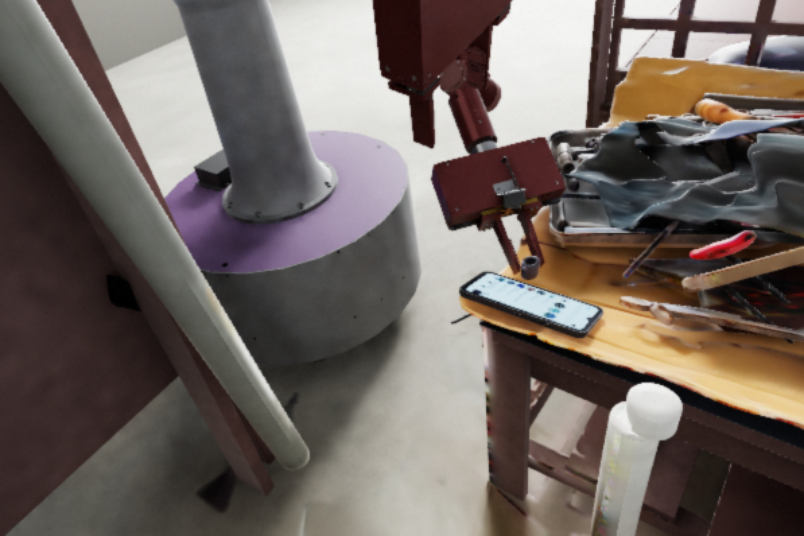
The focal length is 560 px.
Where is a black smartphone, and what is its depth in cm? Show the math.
Pixel: (498, 294)
Opposite edges: (467, 282), (595, 324)
Size in pixels = √((595 − 467)² + (324 − 282)²) = 135 px
Physical size ≈ 15.8 cm
Distance = focal length × physical size ÷ size in pixels = 560 × 15.8 ÷ 135 = 65.5 cm
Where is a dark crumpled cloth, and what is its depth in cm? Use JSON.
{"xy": [793, 187], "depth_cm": 65.2}
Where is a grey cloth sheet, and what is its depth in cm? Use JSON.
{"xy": [727, 128], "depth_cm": 77.0}
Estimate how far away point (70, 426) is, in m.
0.745
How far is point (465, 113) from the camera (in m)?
0.795
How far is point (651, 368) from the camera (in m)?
0.573
